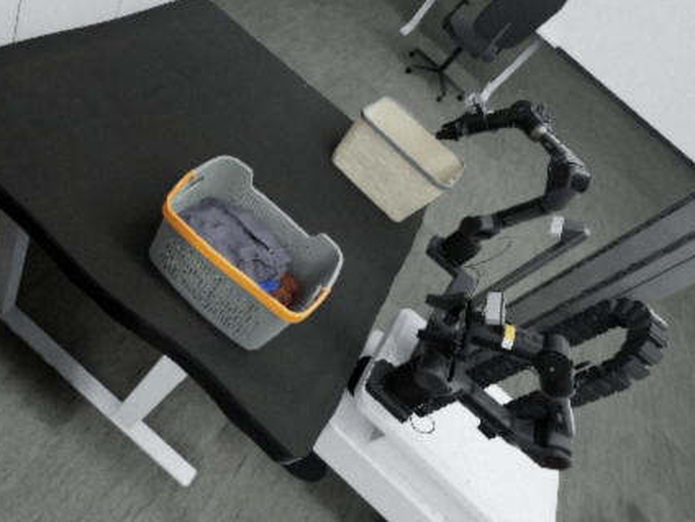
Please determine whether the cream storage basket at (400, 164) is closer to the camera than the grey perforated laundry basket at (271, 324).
No

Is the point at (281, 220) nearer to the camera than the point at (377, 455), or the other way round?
The point at (281, 220)

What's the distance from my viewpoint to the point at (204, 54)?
1.6 m

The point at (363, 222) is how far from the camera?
1.6 m

